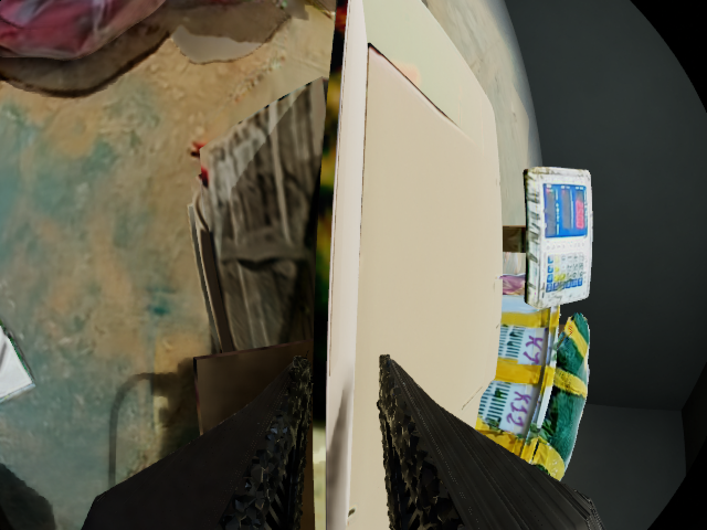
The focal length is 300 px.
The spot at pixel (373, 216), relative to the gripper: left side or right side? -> right
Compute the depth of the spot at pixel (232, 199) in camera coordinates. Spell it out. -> two hundred thirteen millimetres
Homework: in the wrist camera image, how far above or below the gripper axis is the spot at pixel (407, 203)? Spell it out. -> up thirty-seven millimetres
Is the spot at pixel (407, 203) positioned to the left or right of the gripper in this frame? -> right
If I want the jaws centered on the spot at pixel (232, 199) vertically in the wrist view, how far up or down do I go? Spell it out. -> up thirty-one millimetres
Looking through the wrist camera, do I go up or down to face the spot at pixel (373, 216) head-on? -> up
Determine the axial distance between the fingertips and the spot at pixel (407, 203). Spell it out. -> eighty-five millimetres
